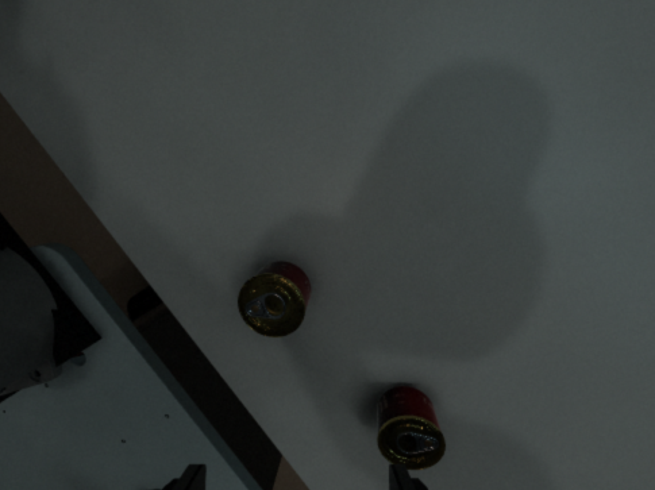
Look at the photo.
- Which way should I jog the tool to line it up with the spot at (80, 408), left or right?
= left
- In which lateral direction, left or right, does the can at (409, 413) sit relative to the gripper?
= right
- What's the horizontal offset of the spot at (566, 459) from the tool tip in this view in meters? Digits only. Use signs: + is right.
= 0.231
- Determine if the end effector, advanced 0.05 m along its pointing direction, would still be short of the can at (409, 413). Reply YES or NO.
= YES.
- How much farther forward along the tool axis is the spot at (566, 459) than the fingertips in meters? Digits only.
= 0.123
